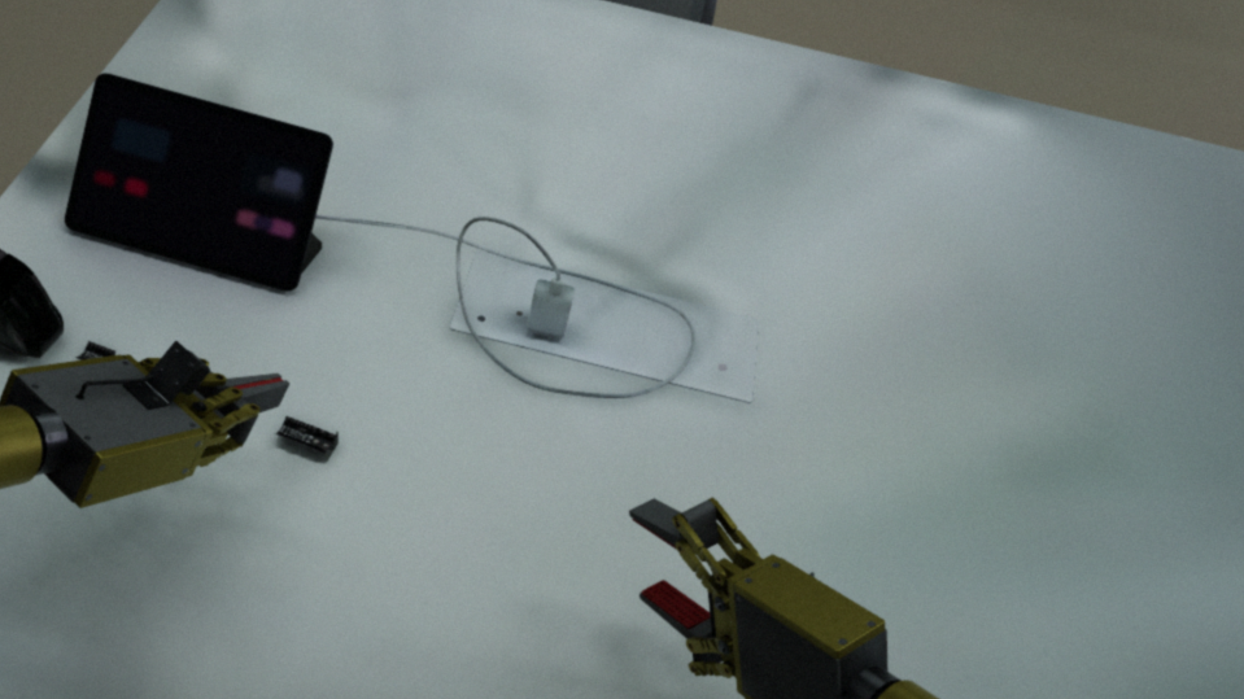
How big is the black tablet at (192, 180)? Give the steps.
True size ~ 23.0 cm
Opposite edges: (79, 149), (316, 215)
Size in pixels = sqrt((316 - 79)**2 + (215 - 149)**2) = 246 px
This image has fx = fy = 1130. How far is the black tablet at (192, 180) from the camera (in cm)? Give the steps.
Depth = focal length * true size / size in pixels = 1130 * 23.0 / 246 = 105.7 cm
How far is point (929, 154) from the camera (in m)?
1.35
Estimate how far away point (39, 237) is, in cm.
104.7
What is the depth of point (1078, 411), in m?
1.10
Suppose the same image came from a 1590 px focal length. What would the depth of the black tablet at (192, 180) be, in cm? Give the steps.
Depth = focal length * true size / size in pixels = 1590 * 23.0 / 246 = 148.7 cm
